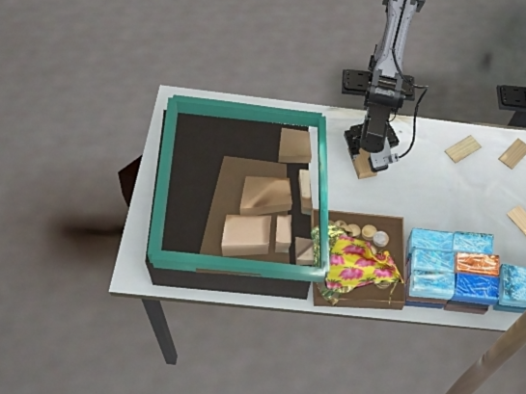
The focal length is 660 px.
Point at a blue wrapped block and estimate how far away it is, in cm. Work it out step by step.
Pixel: (464, 283)
Endpoints: (454, 286), (498, 291)
Apparent size = √((498 - 454)² + (291 - 286)²) = 44 px
Physical size ≈ 10.1 cm
Depth = focal length · physical size / apparent size = 660 · 10.1 / 44 = 151.5 cm
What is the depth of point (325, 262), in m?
1.390
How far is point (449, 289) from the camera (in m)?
1.474
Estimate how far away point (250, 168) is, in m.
1.520
